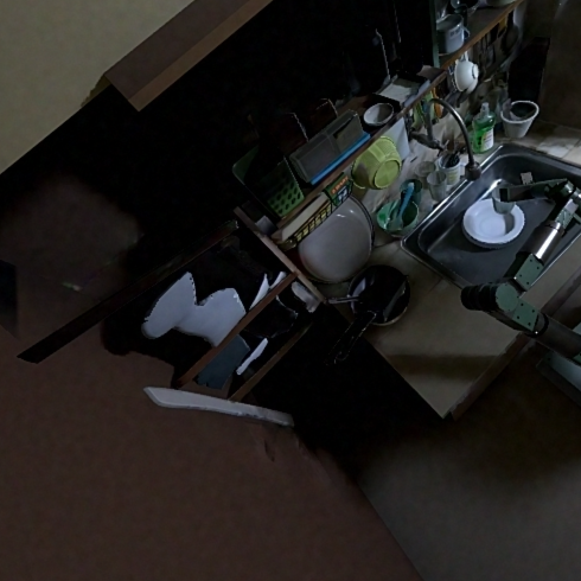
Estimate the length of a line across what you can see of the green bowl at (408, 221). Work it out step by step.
Physical size ≈ 15.0 cm
Opposite edges: (377, 216), (417, 216)
Apparent size = 417 - 377 = 40 px
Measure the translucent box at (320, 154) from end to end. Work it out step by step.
Physical size ≈ 19.9 cm
Opposite edges: (297, 173), (360, 123)
Apparent size = √((360 - 297)² + (173 - 123)²) = 80 px
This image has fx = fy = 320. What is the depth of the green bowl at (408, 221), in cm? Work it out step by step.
Distance from the camera = focal length × physical size / apparent size = 320 × 15.0 / 40 = 120.0 cm
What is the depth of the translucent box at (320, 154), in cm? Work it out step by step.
Distance from the camera = focal length × physical size / apparent size = 320 × 19.9 / 80 = 79.6 cm
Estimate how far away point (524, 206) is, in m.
1.253
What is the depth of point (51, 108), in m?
0.565
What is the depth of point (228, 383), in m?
1.338
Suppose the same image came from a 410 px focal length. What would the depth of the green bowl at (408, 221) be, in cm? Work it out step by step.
Distance from the camera = focal length × physical size / apparent size = 410 × 15.0 / 40 = 153.8 cm
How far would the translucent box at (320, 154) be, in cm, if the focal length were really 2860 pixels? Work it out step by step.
Distance from the camera = focal length × physical size / apparent size = 2860 × 19.9 / 80 = 711.4 cm
